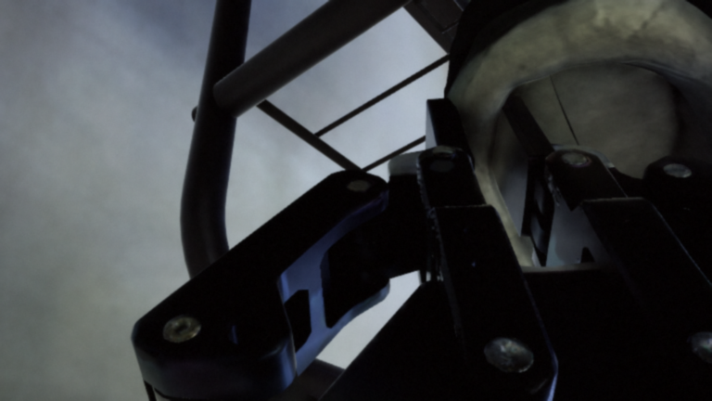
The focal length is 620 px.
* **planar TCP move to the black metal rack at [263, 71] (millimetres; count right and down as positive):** -63, -2
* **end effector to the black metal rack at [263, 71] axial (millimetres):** 43
